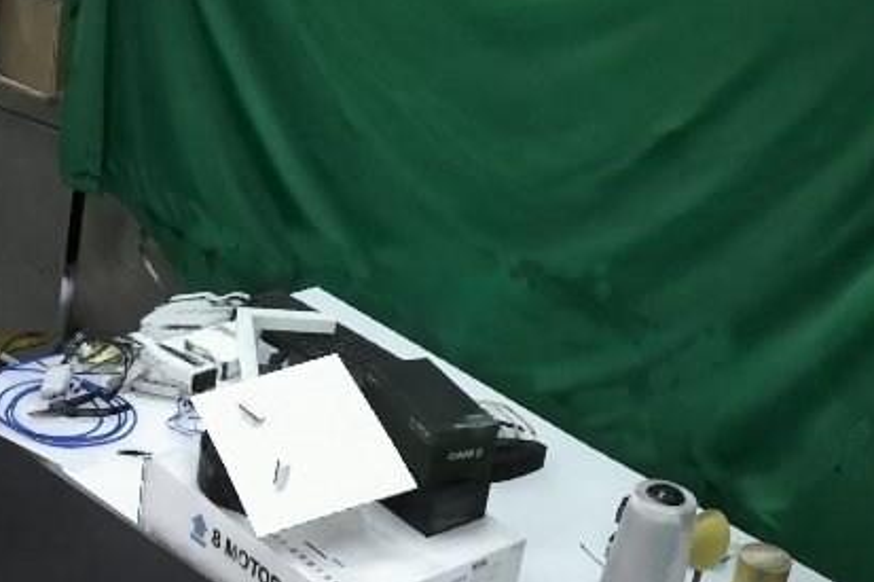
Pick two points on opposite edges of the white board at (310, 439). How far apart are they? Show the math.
Actual span ≈ 21.4 cm
Edges: (226, 467), (376, 419)
Span in the image = sqrt((376 - 226)^2 + (467 - 419)^2) = 157 px
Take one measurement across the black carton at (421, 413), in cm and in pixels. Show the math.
Actual span ≈ 22.3 cm
Edges: (372, 364), (484, 476)
Span in the image = sqrt((484 - 372)^2 + (476 - 364)^2) = 158 px
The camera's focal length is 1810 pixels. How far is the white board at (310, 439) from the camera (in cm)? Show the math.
Distance from the camera = focal length * actual span / span in the image = 1810 * 21.4 / 157 = 246.7 cm
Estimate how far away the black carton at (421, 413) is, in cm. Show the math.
Distance from the camera = focal length * actual span / span in the image = 1810 * 22.3 / 158 = 255.5 cm
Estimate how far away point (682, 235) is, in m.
2.78
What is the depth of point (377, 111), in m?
3.16
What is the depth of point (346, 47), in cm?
318.4
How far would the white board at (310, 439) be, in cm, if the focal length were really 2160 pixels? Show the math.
Distance from the camera = focal length * actual span / span in the image = 2160 * 21.4 / 157 = 294.4 cm
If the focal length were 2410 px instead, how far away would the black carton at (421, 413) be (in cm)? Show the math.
Distance from the camera = focal length * actual span / span in the image = 2410 * 22.3 / 158 = 340.1 cm
